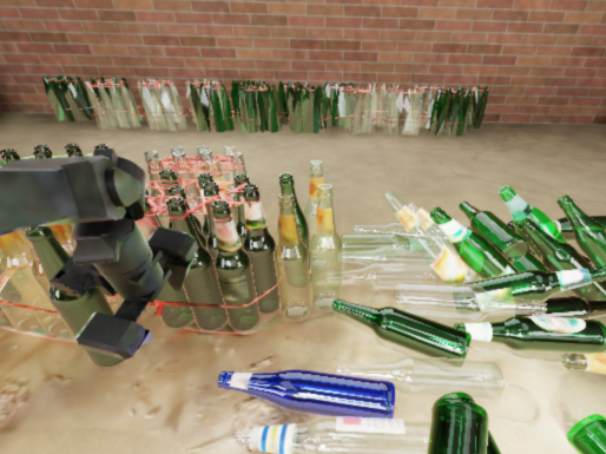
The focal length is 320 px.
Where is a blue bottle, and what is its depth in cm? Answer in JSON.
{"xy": [311, 390], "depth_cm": 46.7}
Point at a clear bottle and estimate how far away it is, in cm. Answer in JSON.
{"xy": [317, 440], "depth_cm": 40.8}
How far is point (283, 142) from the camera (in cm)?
189.3
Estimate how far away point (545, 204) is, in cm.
120.5
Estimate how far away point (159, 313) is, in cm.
58.8
